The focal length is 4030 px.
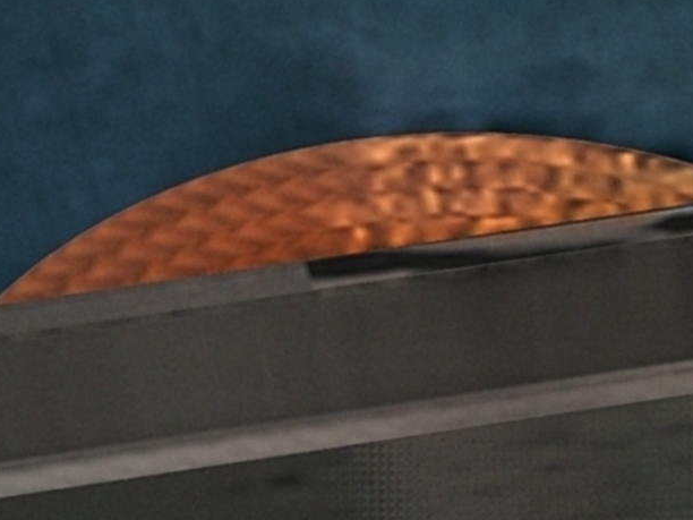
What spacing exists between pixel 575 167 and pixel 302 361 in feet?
0.187

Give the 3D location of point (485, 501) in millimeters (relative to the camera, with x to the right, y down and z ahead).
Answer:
(17, 29, 481)

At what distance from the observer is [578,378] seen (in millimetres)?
496

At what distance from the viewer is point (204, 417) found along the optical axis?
48.9 cm

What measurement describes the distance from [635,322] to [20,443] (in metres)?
0.077

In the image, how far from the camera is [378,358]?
492mm

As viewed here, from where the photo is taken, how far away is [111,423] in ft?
1.597

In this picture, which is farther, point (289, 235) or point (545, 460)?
point (289, 235)

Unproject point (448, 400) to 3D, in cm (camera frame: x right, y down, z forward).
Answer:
(1.3, 1.7, 49.4)

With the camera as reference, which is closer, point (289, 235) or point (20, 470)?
point (20, 470)

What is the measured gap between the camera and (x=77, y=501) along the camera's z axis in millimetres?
480

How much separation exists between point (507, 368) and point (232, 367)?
0.034 metres

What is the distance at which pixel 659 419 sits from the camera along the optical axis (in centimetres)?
49.2

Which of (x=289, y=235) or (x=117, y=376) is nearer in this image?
(x=117, y=376)

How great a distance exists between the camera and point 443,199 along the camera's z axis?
523mm

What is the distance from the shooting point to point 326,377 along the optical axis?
49.1cm

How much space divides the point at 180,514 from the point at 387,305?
0.038 metres

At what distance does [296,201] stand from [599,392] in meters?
0.052

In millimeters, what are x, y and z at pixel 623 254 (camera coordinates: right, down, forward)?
(34, -1, 498)

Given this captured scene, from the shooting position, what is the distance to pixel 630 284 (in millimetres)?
498
